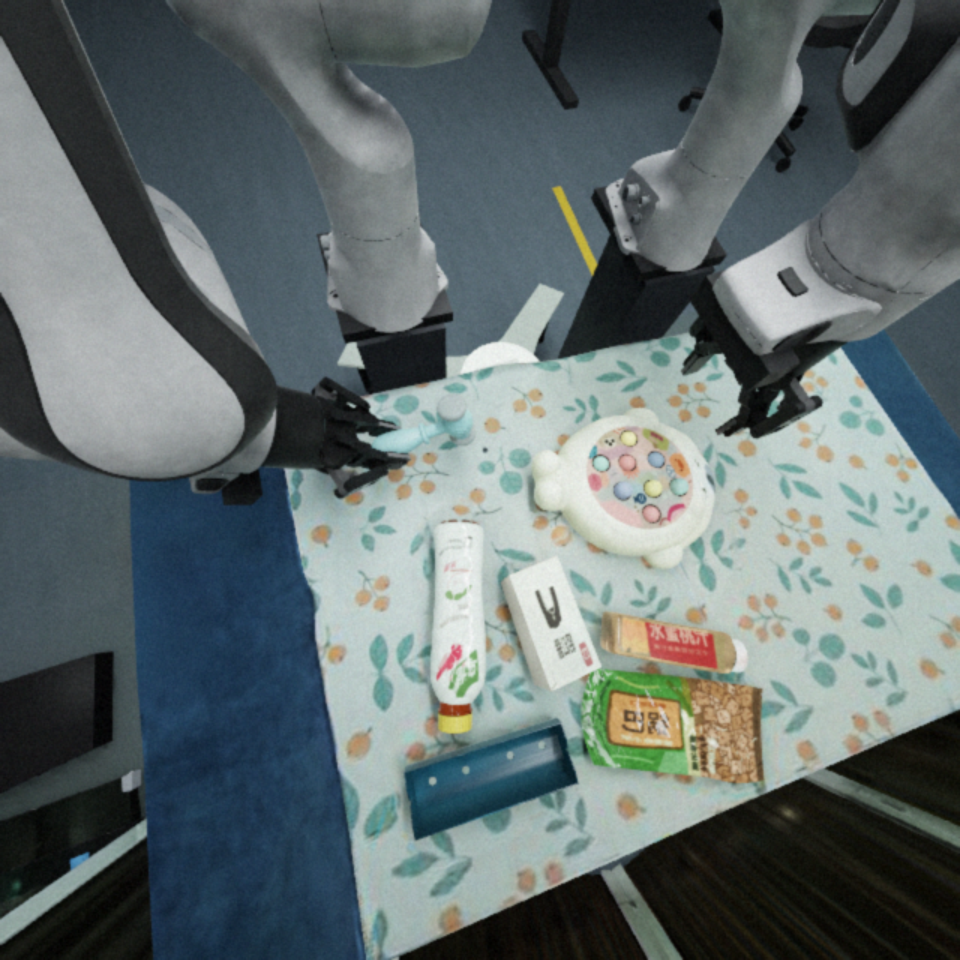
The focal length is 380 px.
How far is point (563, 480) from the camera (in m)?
0.495
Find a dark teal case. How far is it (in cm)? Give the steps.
Location: (488, 758)
Edges: (411, 802), (566, 751)
Apparent size = √((566 - 411)² + (802 - 751)²) = 163 px
Real size ≈ 17.7 cm
Depth = focal length × real size / apparent size = 380 × 17.7 / 163 = 41.3 cm
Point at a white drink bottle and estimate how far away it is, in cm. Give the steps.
Location: (449, 672)
Edges: (433, 618), (484, 618)
Apparent size = 484 - 433 = 51 px
Real size ≈ 5.6 cm
Depth = focal length × real size / apparent size = 380 × 5.6 / 51 = 41.7 cm
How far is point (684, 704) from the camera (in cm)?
43.5
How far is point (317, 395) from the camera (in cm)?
40.3
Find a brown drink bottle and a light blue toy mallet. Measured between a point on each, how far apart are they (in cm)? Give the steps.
Brown drink bottle: at (614, 630), depth ≈ 44.0 cm
Light blue toy mallet: at (461, 434), depth ≈ 45.6 cm
Gap in the image plane ≈ 28.7 cm
Depth gap = 45.6 - 44.0 = 1.6 cm
Total distance = √(gap in the image plane² + depth gap²) = √(28.7² + 1.6²) = 28.7 cm
